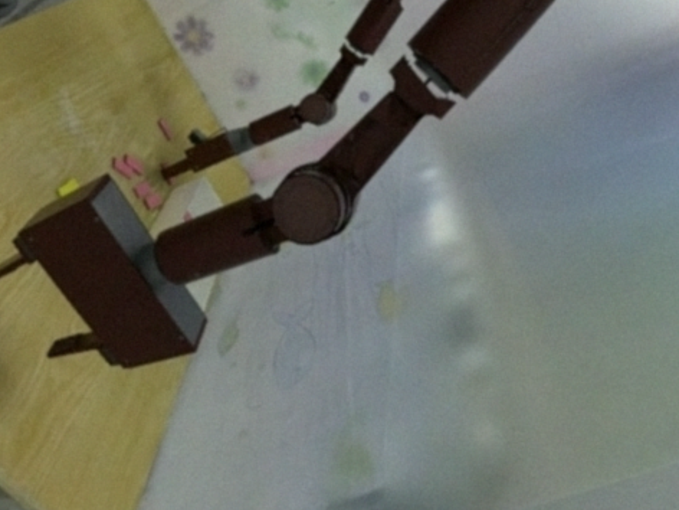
Query: distance camera the point at (158,68)
(A) 57.2 centimetres
(B) 106.2 centimetres
(C) 197.1 centimetres
(D) 30.8 centimetres
Result: B
Query: Is the point at (390,12) nearer than 60 centimetres to the camera or not?
(A) Yes
(B) No
Result: B
Query: Let me know the depth of the point at (130,25).
(A) 98.9 centimetres
(B) 34.7 centimetres
(C) 58.6 centimetres
Result: A
Query: From the camera, how far is the point at (110,474)?
(A) 59.1 centimetres
(B) 28.6 centimetres
Result: A
Query: How much distance separates the camera from the point at (133,88)?
(A) 151.8 centimetres
(B) 402.8 centimetres
(C) 93.1 centimetres
(D) 247.2 centimetres
Result: C
Query: Of the point at (71,10) and the point at (636,504), which has the smaller depth?
(A) the point at (71,10)
(B) the point at (636,504)
Result: A
Query: What is the distance between the point at (71,10) and the point at (110,474), measured point to point?
(A) 168.4 centimetres
(B) 35.7 centimetres
(C) 77.6 centimetres
Result: C
